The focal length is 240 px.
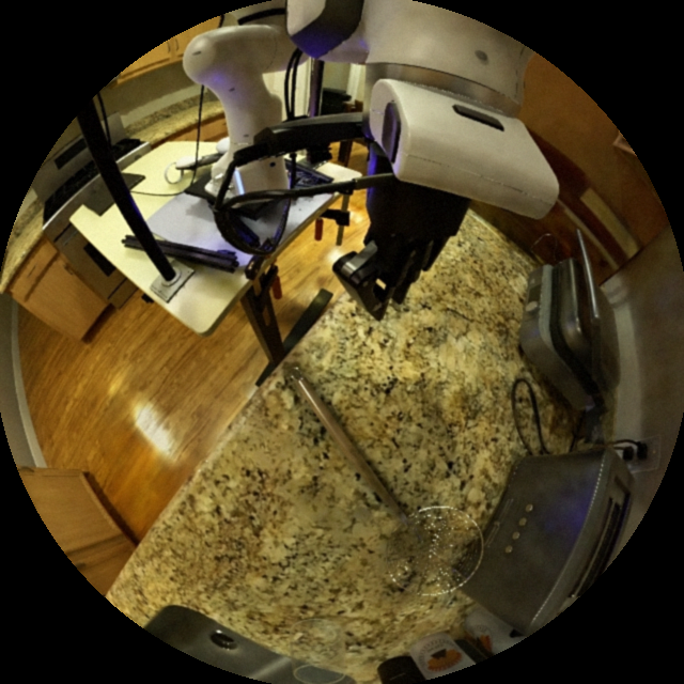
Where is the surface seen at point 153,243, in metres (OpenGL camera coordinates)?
(-0.339, 0.177, -0.312)

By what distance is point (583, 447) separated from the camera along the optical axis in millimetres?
307

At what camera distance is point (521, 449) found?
1.045 ft

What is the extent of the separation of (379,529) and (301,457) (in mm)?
151

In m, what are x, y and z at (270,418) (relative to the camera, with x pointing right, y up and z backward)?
(-0.095, -0.102, -0.301)

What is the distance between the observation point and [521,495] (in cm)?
23.5

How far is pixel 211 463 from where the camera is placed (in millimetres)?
264

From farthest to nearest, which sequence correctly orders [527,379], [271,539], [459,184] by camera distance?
[527,379]
[271,539]
[459,184]

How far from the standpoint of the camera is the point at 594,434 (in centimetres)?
23.9

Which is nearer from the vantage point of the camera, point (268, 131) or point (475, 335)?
point (268, 131)

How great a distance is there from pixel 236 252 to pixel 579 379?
756mm

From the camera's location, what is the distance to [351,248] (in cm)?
163.2

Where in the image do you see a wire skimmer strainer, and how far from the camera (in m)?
[342,438], 0.287 m

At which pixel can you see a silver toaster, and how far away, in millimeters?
[552, 504], 171 millimeters

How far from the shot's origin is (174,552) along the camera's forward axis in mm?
194

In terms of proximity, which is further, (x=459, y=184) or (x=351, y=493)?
(x=351, y=493)

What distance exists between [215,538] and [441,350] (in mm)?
452

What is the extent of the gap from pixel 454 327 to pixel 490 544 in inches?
14.52

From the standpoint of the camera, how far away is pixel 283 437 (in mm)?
294
